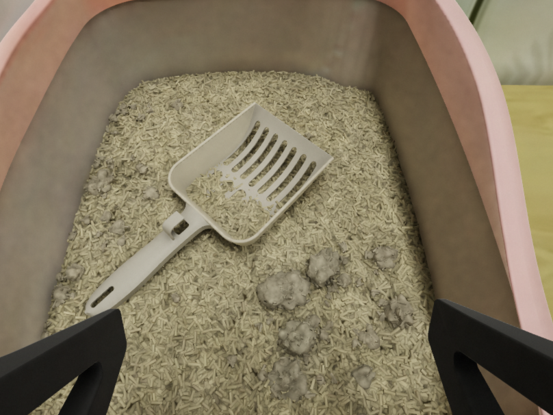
What's the distance to the surface at [358, 407] from the camera position? Reply in plain English.
=> The surface at [358, 407] has a depth from the camera of 9 inches.
In the actual world, the grey litter clumps at pixel [271, 292] is how far from the surface at [422, 294]? Reply in plain English.
=> The estimated distance from the surface at [422, 294] to the grey litter clumps at pixel [271, 292] is 5 inches.
How far from the camera would you say the litter scoop at pixel [157, 249] is? Reply in plain English.
=> From the viewpoint of this photo, the litter scoop at pixel [157, 249] is 11 inches away.
From the litter scoop at pixel [157, 249], how far is the surface at [225, 36]? Reply in plain English.
=> In the real scene, the litter scoop at pixel [157, 249] and the surface at [225, 36] are separated by 9 inches, point to point.
What's the depth of the grey litter clumps at pixel [271, 292] in this frame? Reply in plain English.
=> The distance between the lens and the grey litter clumps at pixel [271, 292] is 10 inches.
depth from camera for the surface at [17, 43]
Reply in plain English.
=> From the viewpoint of this photo, the surface at [17, 43] is 9 inches away.
How far is the surface at [70, 264] from where the picture was taken? Reply in plain English.
=> The camera is separated from the surface at [70, 264] by 11 inches.
distance the surface at [70, 264] and the surface at [454, 119]
Reply in plain English.
=> The distance of the surface at [70, 264] from the surface at [454, 119] is about 12 inches.
